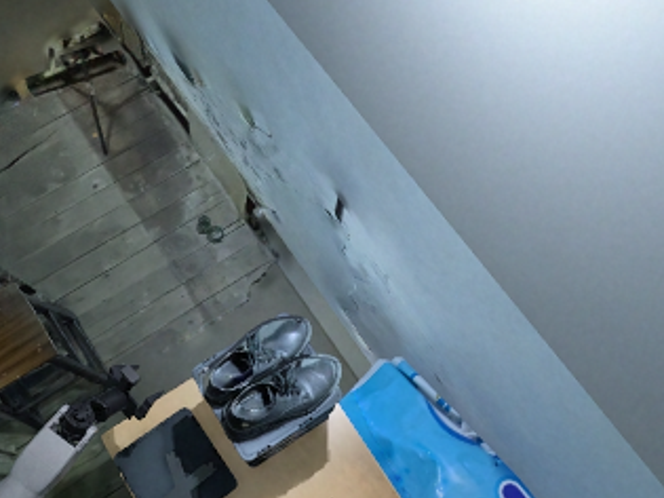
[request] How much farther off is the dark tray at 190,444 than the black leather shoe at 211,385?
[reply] Approximately 35cm.
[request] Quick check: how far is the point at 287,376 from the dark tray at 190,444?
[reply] Approximately 50cm.
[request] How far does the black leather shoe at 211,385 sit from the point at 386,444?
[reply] Approximately 70cm.
